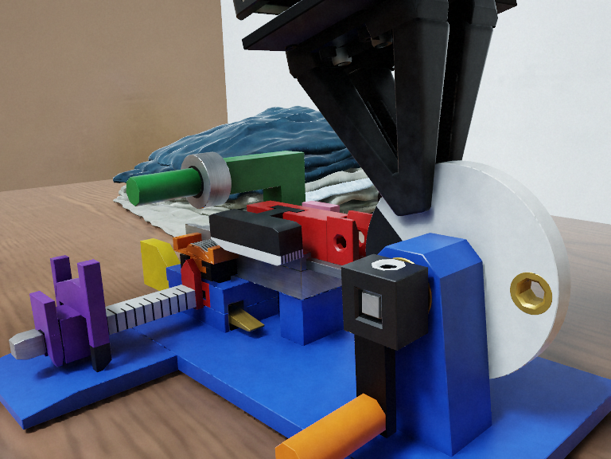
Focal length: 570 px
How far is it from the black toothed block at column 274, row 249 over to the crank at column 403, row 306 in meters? 0.098m
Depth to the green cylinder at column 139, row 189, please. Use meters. 0.283m
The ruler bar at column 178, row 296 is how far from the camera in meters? 0.308m
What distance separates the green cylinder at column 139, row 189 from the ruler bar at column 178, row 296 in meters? 0.063m
